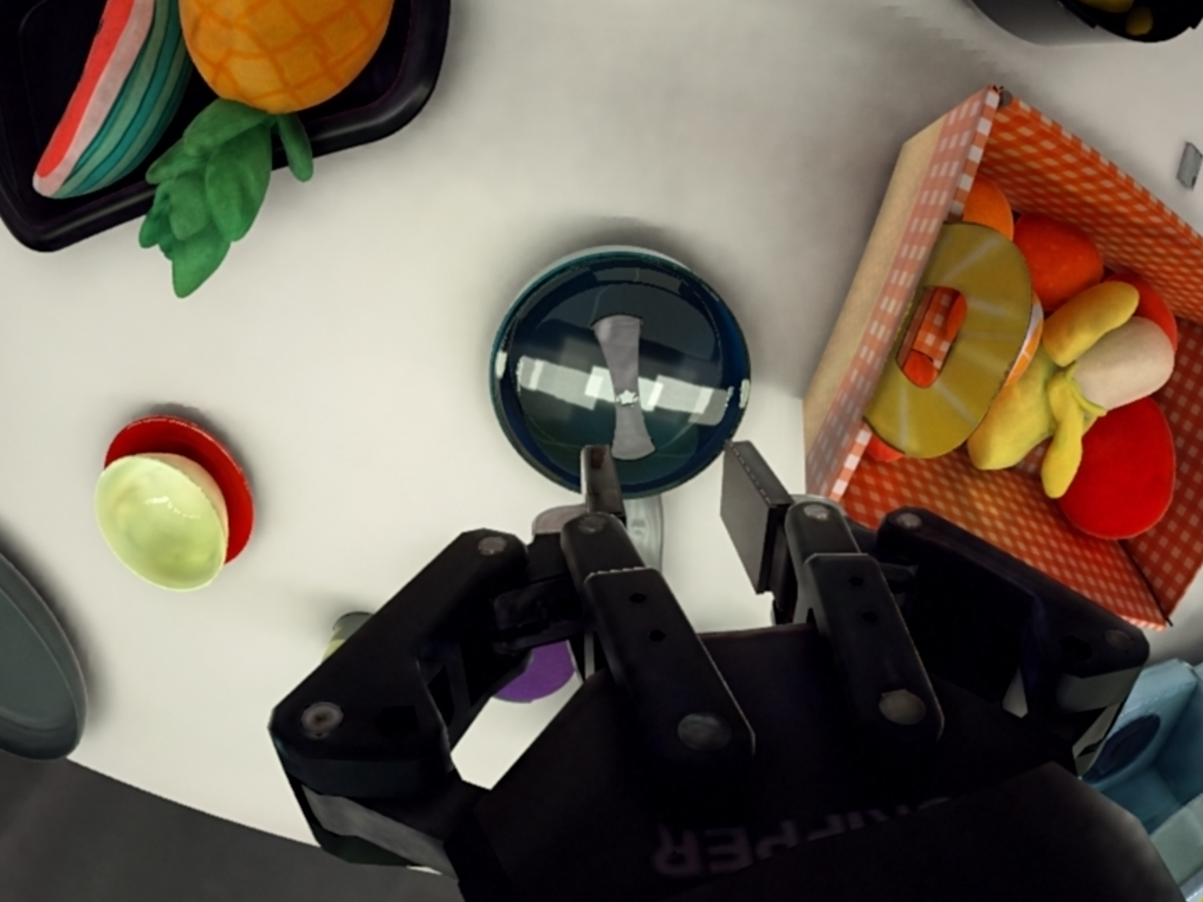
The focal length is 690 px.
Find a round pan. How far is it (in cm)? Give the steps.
Position in the image: (673, 411)
Endpoints: (493, 378), (750, 378)
Size in the image = 750 - 493 = 257 px
True size ~ 11.1 cm
Depth = focal length * true size / size in the image = 690 * 11.1 / 257 = 29.8 cm
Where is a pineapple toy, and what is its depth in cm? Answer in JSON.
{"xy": [294, 54], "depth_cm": 19.6}
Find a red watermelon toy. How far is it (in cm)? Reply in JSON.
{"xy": [135, 86], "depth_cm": 21.6}
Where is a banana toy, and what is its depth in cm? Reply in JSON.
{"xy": [1059, 401], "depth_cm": 24.8}
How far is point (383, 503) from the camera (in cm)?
35.5
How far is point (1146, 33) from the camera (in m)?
0.168
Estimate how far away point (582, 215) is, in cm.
28.9
